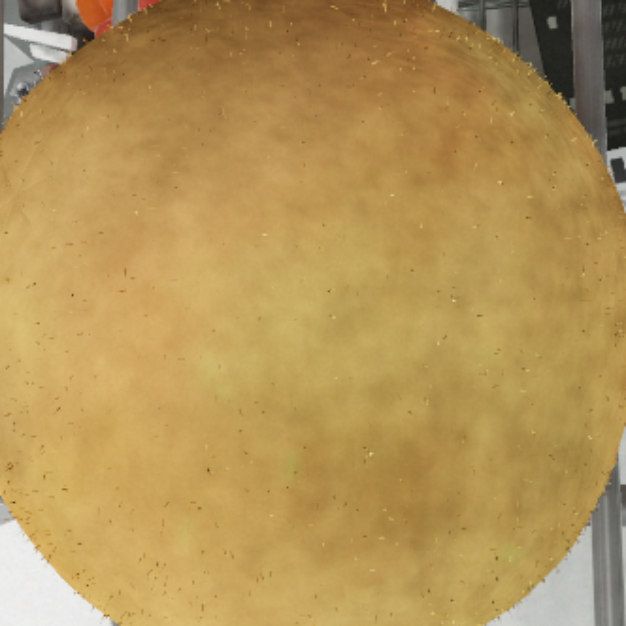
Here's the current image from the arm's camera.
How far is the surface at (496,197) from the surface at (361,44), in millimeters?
approx. 16 millimetres
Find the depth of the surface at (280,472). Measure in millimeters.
approx. 83 millimetres
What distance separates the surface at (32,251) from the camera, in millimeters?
approx. 88 millimetres
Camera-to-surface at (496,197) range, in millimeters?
approx. 87 millimetres
